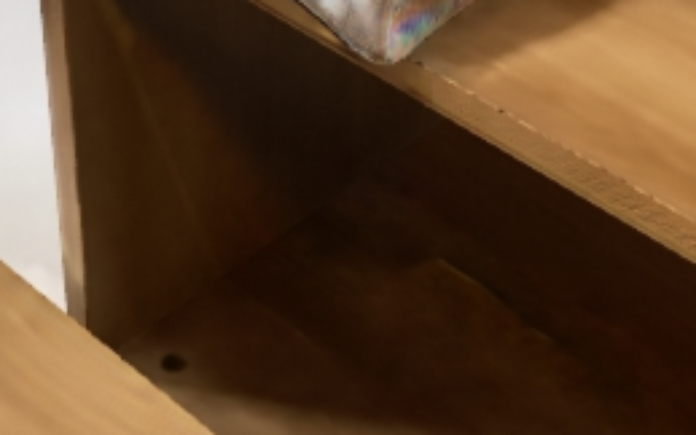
point <450, 9>/point <151, 409> closer to camera - Point <151, 409>.
distance to point <388, 36> minus distance to point <17, 350> - 5.1 inches.
straight-line distance point <151, 409> to point <450, 9> - 9.6 inches.
